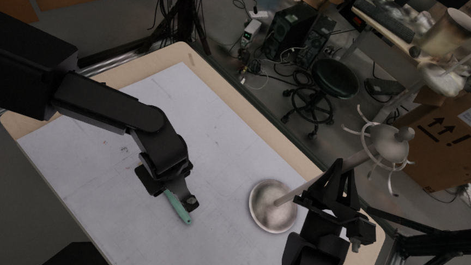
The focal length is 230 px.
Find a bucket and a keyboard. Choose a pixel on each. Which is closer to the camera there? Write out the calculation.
Bucket: pixel (454, 24), depth ≈ 123.6 cm
Keyboard: pixel (403, 31), depth ≈ 140.4 cm
Depths: 123.6 < 140.4
Closer: bucket
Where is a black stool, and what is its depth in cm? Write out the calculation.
Location: (336, 86)
Edges: (300, 116), (348, 67)
Span in pixels = √((348 - 300)² + (116 - 67)²) = 69 px
Real span ≈ 42.3 cm
Distance = focal length · real span / span in pixels = 230 · 42.3 / 69 = 141.0 cm
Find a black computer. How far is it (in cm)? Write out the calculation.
Location: (281, 35)
Edges: (270, 59), (303, 2)
Span in pixels = √((303 - 270)² + (59 - 2)²) = 66 px
Real span ≈ 51.1 cm
Distance = focal length · real span / span in pixels = 230 · 51.1 / 66 = 178.1 cm
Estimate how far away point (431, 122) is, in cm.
143.3
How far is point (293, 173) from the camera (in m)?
0.73
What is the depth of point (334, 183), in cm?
36.4
